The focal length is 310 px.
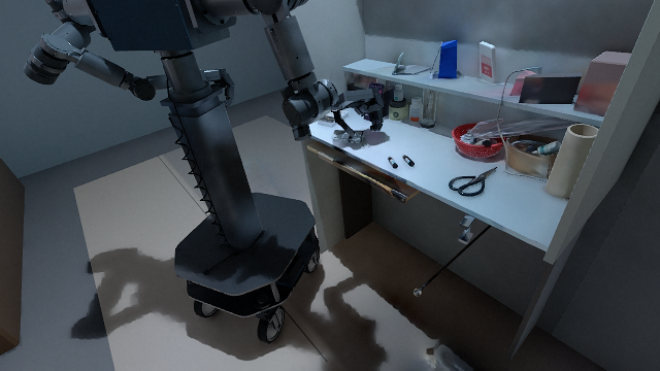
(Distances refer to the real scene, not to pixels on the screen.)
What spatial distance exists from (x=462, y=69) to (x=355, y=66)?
1.504 ft

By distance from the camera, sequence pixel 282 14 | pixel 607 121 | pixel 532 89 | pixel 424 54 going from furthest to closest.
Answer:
pixel 424 54 > pixel 532 89 > pixel 282 14 > pixel 607 121

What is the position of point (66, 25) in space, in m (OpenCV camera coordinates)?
(-0.849, -0.517, 1.008)

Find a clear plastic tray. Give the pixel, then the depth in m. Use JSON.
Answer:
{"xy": [359, 136], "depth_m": 1.269}

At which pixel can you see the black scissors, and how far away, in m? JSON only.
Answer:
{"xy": [485, 174], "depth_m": 0.958}

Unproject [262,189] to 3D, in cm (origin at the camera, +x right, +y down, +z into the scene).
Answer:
(-53.6, 2.9, 248.2)

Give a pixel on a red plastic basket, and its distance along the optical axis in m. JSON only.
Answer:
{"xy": [467, 146], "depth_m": 1.028}

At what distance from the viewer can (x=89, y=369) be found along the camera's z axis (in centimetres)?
143.5

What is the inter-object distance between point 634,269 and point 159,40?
159.3cm

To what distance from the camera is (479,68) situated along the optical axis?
109.0 centimetres

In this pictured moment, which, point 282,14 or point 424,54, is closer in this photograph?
point 282,14

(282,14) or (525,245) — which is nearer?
(282,14)

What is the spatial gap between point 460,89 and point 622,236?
2.231 ft

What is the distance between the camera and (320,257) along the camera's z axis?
6.044ft

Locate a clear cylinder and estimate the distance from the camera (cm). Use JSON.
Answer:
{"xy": [427, 105], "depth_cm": 121.5}

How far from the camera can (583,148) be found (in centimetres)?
75.4

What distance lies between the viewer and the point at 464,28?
1068mm

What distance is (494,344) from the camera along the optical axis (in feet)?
4.396

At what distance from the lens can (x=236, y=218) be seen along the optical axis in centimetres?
127.3

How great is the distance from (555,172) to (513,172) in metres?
0.142

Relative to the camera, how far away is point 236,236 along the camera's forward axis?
1332 mm
